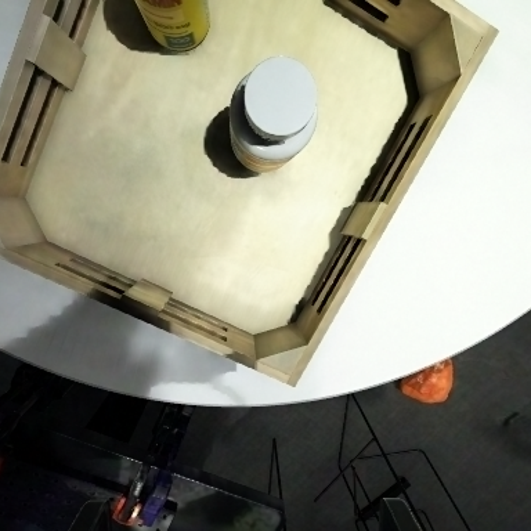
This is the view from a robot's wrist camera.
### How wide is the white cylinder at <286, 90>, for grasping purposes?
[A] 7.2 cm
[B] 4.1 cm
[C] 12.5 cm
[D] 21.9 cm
[B]

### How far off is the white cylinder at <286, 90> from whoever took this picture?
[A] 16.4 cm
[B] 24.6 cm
[A]

